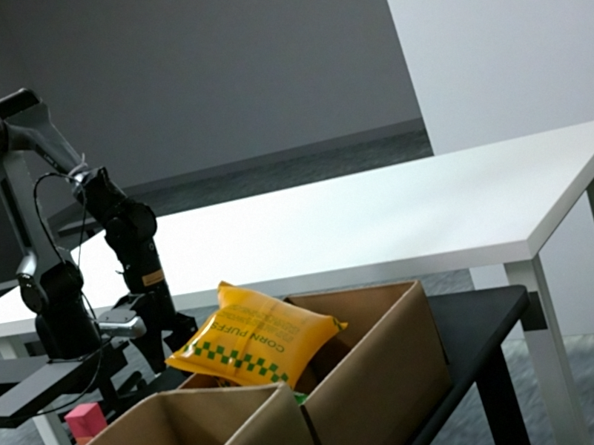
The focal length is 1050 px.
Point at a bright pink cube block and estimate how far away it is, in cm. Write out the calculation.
Pixel: (92, 417)
Edge pixels: (70, 428), (102, 412)
Apparent span = sqrt((102 - 70)**2 + (428 - 412)**2) = 36 px
Real span ~ 4.9 cm
Depth = focal length * real span / apparent span = 1050 * 4.9 / 36 = 142.9 cm
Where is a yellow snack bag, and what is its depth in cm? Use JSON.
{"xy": [233, 346], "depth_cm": 119.8}
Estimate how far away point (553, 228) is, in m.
1.667
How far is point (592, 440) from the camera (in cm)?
253.9
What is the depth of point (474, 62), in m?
2.846
